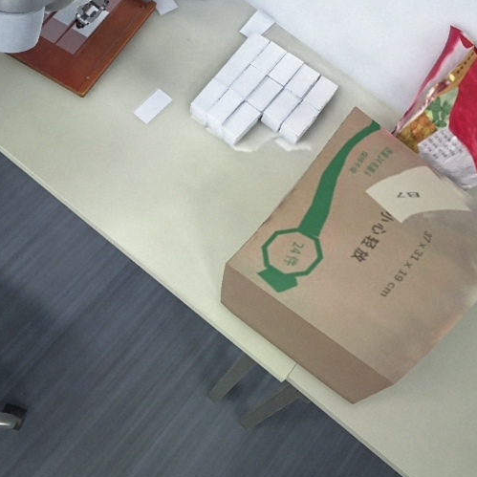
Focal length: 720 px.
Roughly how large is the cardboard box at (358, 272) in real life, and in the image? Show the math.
Physical size ≈ 39.8 cm
Endpoints: (290, 358), (439, 171)
Apparent size = √((439 - 290)² + (358 - 171)²) = 239 px
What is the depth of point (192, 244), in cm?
129.6
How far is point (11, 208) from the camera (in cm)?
203.7
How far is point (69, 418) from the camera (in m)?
1.82
